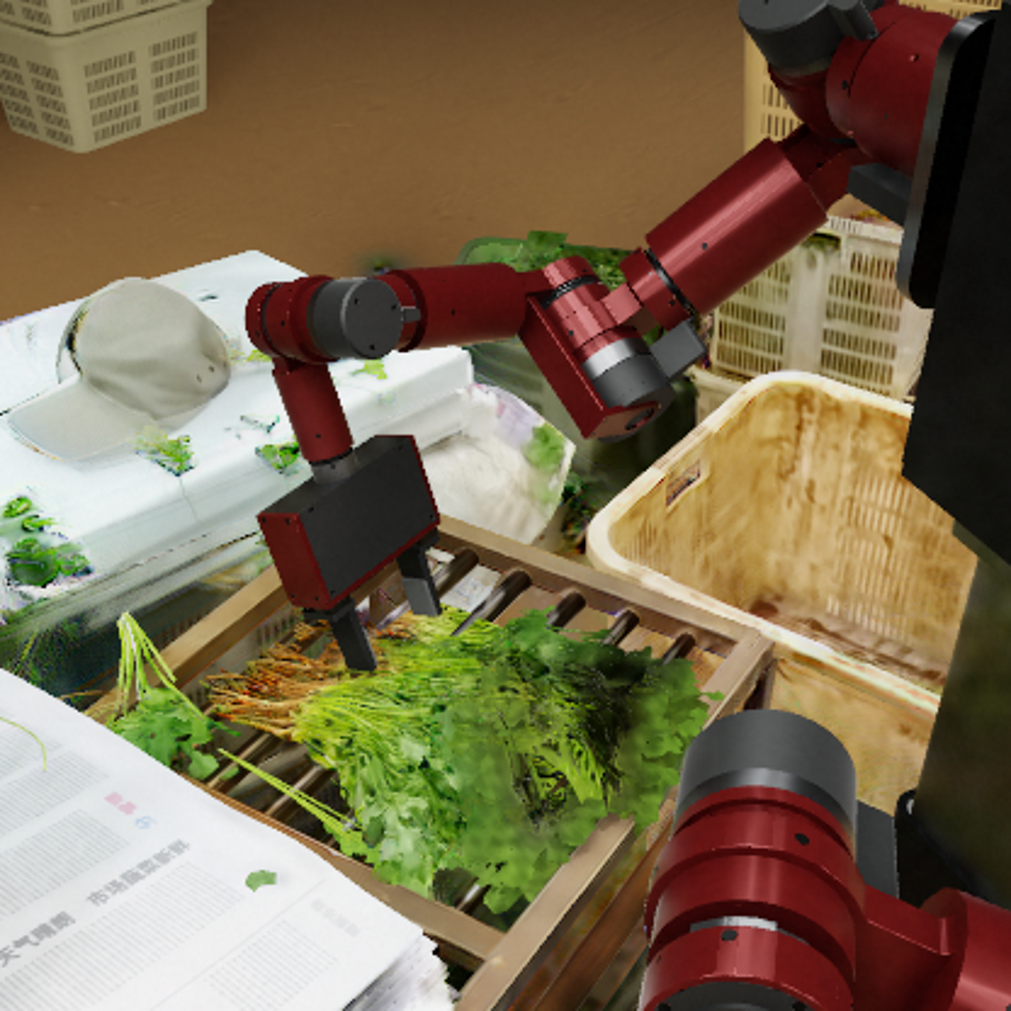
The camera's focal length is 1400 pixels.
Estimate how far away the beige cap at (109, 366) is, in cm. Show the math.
Real span ≈ 23.0 cm
Edge pixels: (7, 418), (207, 318)
Apparent span = √((207 - 7)² + (418 - 318)²) = 224 px
Distance from the camera = focal length · real span / apparent span = 1400 · 23.0 / 224 = 143.8 cm
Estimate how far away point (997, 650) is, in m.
0.962
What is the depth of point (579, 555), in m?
2.696
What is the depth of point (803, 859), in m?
0.385
